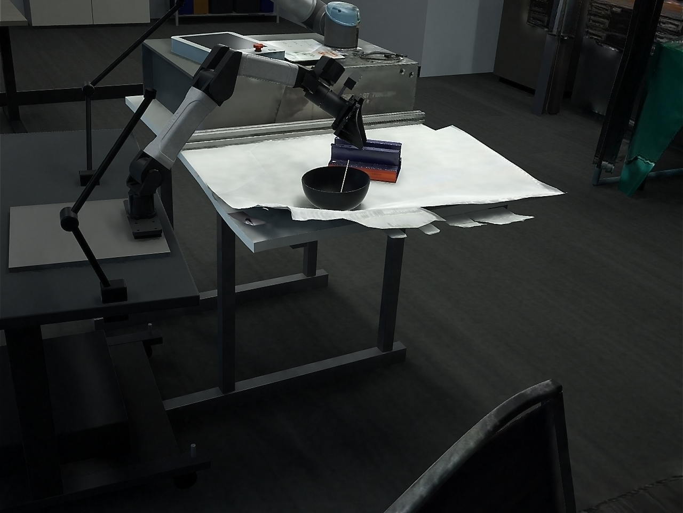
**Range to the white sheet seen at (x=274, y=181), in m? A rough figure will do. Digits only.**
2.1

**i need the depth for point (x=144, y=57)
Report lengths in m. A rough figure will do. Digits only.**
2.6

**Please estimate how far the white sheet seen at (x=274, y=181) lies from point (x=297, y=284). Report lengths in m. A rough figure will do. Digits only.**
1.3

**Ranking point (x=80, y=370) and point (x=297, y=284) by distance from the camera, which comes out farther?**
point (x=297, y=284)

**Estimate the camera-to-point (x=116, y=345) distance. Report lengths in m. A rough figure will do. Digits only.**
2.7

